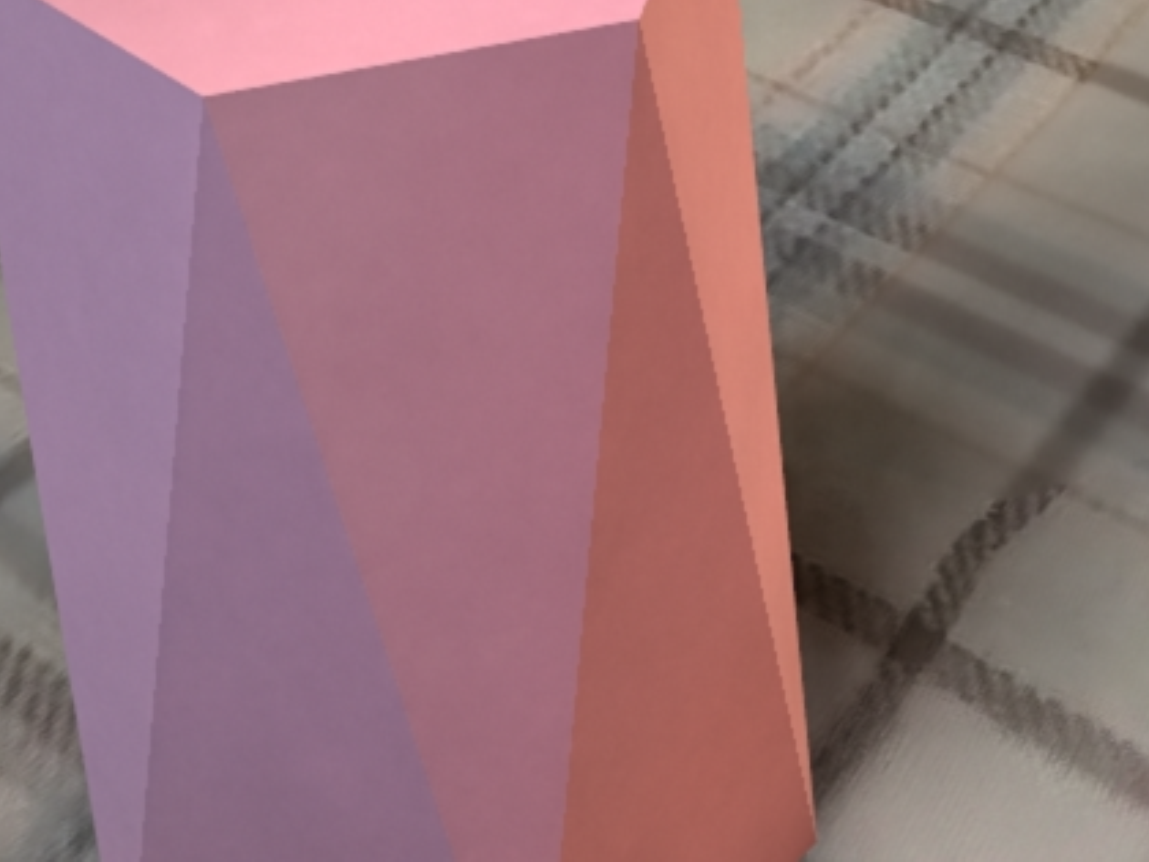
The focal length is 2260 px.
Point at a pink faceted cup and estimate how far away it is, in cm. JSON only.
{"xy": [324, 266], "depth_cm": 14.5}
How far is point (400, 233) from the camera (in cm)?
14.5
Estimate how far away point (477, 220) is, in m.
0.15
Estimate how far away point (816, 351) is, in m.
0.26
